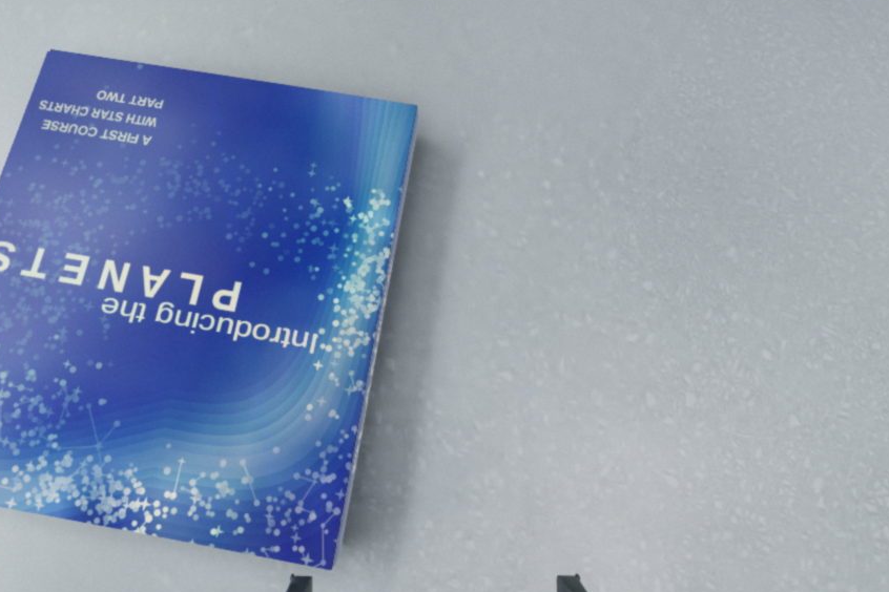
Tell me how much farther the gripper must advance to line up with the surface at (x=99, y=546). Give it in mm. 76 mm
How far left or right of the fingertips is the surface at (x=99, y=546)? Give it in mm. 168 mm to the left
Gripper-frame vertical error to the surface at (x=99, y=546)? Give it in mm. 16 mm down
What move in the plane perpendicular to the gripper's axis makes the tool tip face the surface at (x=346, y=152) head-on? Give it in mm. 42 mm to the left, 188 mm up
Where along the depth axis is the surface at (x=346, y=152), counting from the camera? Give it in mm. 271 mm
